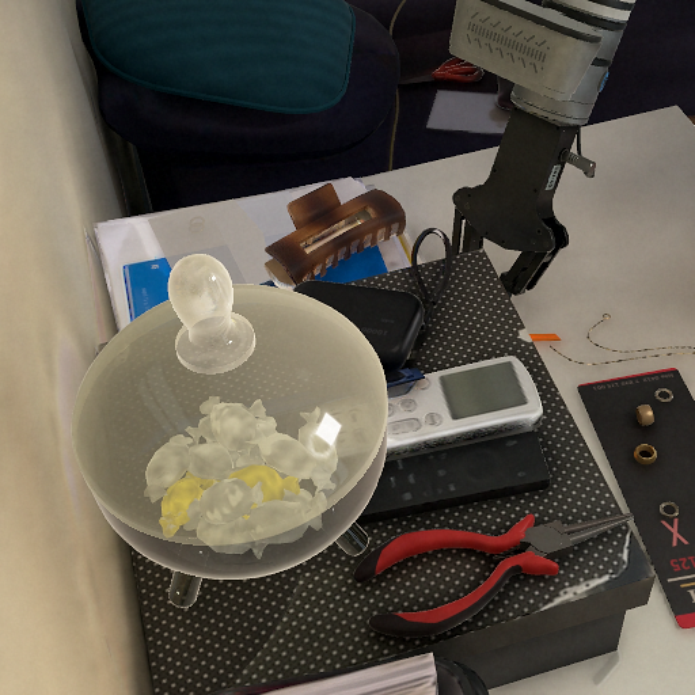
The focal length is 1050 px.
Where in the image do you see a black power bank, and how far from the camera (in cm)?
(360, 304), 65.5 cm

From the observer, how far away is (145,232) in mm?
790

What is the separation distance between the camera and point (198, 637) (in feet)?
1.76

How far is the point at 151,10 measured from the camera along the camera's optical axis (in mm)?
1322

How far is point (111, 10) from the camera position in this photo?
1.34 m

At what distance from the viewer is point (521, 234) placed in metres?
0.75

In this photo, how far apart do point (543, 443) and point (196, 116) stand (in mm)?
906

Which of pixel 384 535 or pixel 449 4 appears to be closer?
pixel 384 535

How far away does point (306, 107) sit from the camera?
1300mm

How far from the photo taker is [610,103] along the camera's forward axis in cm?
148.2

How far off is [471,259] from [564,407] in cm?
13.8

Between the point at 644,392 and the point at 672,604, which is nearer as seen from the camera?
the point at 672,604

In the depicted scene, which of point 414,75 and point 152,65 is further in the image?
point 414,75

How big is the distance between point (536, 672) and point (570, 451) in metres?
0.13

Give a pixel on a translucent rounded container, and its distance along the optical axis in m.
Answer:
(314, 540), 0.470 m

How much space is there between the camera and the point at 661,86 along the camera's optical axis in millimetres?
1503

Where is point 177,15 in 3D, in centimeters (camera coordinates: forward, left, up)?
(131.5, 21.3, 41.5)

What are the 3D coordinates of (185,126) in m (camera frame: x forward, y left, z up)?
(1.365, 0.210, 0.286)

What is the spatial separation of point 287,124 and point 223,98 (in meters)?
0.13

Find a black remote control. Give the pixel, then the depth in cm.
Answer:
(479, 466), 57.8 cm
